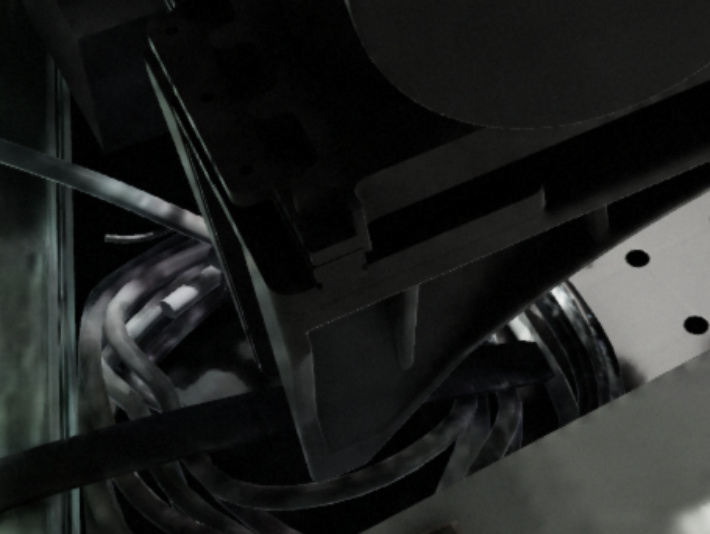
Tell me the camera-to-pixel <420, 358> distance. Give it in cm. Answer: Pixel <420, 358> has a depth from the camera of 37 cm.
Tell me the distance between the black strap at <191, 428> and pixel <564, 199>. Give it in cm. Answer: The actual distance between the black strap at <191, 428> and pixel <564, 199> is close to 11 cm.
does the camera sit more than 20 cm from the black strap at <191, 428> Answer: Yes
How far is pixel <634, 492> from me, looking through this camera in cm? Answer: Pixel <634, 492> has a depth from the camera of 37 cm.
